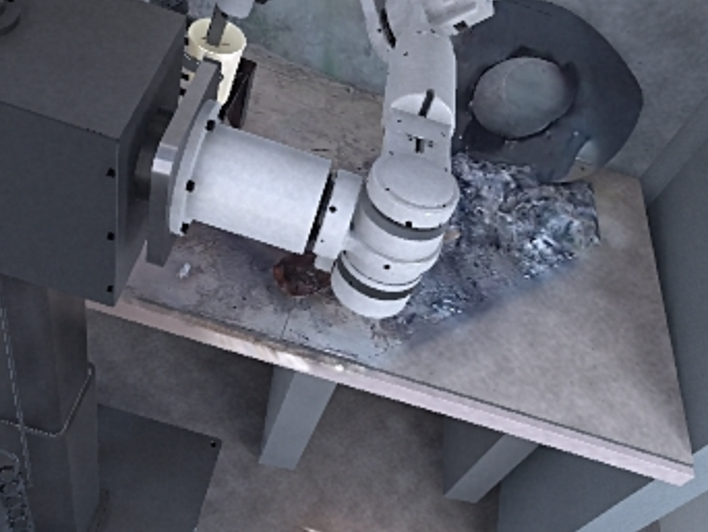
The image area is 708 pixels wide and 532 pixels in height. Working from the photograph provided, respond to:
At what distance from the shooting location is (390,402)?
2315 millimetres

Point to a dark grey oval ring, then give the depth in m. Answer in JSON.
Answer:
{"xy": [506, 36], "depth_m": 1.606}

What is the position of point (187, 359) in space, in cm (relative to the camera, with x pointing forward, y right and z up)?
(222.5, -48.8, -27.7)

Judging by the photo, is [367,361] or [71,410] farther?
[367,361]

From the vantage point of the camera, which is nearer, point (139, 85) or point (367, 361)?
point (139, 85)

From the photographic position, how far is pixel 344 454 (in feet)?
7.116

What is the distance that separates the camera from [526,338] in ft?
4.726

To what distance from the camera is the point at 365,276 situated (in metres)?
0.741

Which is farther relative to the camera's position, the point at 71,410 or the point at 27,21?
the point at 71,410

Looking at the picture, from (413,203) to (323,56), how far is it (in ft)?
3.632

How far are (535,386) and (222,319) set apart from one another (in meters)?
0.569

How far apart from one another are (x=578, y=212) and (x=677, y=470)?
1.919ft

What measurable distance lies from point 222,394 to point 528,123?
3.661 ft

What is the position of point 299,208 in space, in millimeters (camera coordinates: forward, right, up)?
(699, -50, 50)

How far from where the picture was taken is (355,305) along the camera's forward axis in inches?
30.39

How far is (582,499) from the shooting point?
5.630 ft

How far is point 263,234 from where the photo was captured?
719 millimetres

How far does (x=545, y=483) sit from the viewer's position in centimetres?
193.9
